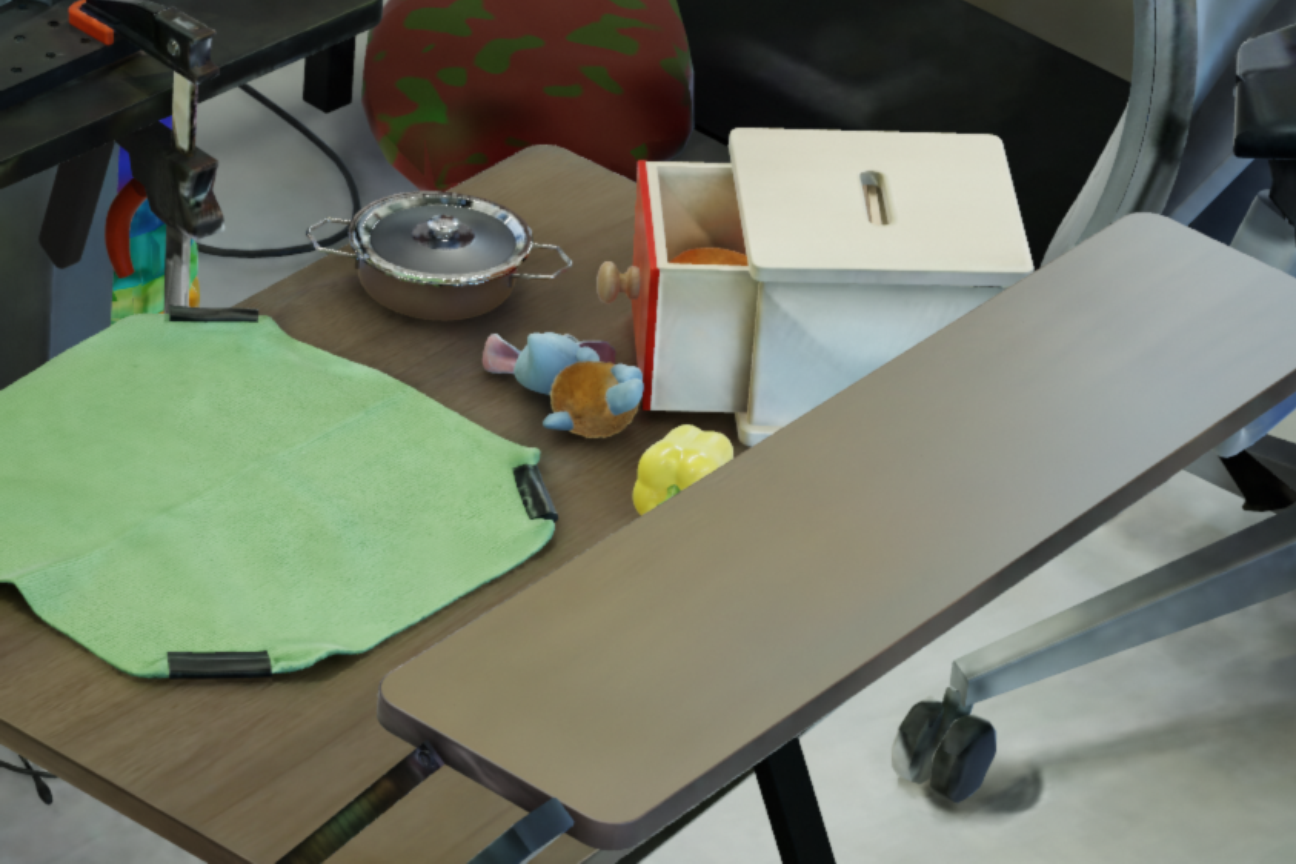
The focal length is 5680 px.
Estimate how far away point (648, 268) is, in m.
2.994
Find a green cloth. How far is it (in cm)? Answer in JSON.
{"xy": [323, 472], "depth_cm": 295.1}
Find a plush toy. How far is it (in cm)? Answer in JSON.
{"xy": [583, 366], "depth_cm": 301.1}
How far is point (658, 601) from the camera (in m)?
2.659
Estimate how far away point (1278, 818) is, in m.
3.958
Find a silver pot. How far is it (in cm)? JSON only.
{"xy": [474, 294], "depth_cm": 308.6}
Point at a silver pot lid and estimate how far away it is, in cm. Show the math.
Pixel: (398, 231)
Edges: (353, 237), (533, 237)
Size in pixels = 533 - 353 = 180 px
Real size ≈ 9.8 cm
Depth = focal length * real size / size in pixels = 5680 * 9.8 / 180 = 309.2 cm
